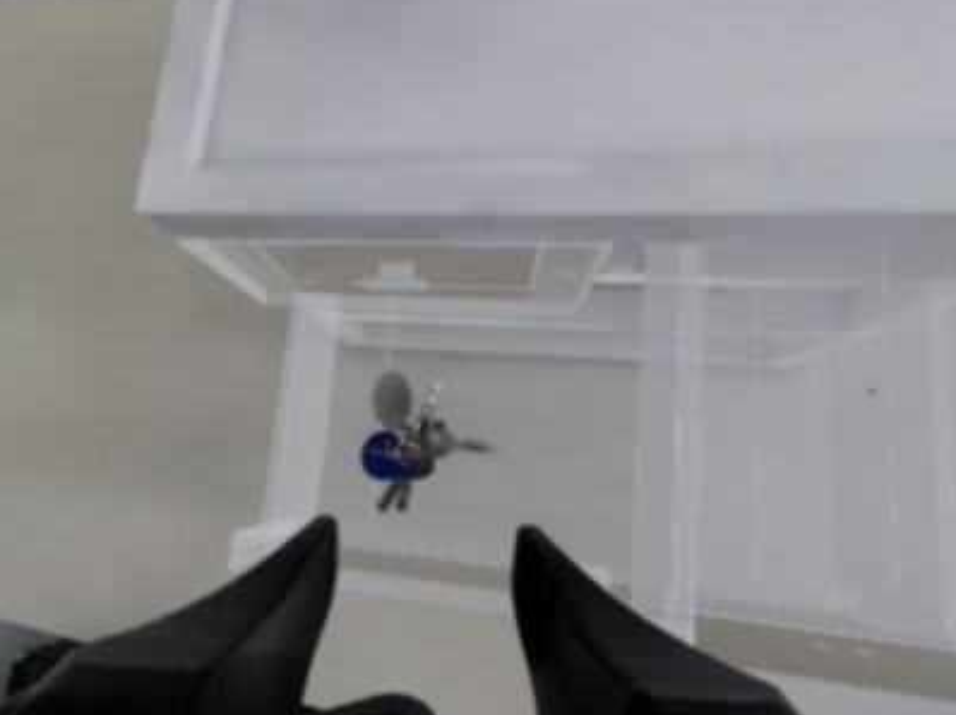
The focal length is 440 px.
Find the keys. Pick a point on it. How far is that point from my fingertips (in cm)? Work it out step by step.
Where the fingertips would meet: pixel (425, 548), depth ≈ 12.4 cm
Keys: pixel (409, 447), depth ≈ 26.6 cm
Forward = object depth − fingertip depth = 26.6 − 12.4 = 14.2 cm
Right of the fingertips ≈ -0.8 cm
Down from the fingertips ≈ -1.5 cm
Total distance = √(forward² + right² + down²) = √(14.2² + (-0.8)² + (-1.5)²) = 14.3 cm
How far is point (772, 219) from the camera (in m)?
0.127
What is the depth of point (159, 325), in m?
0.428
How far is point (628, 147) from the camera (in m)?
0.137
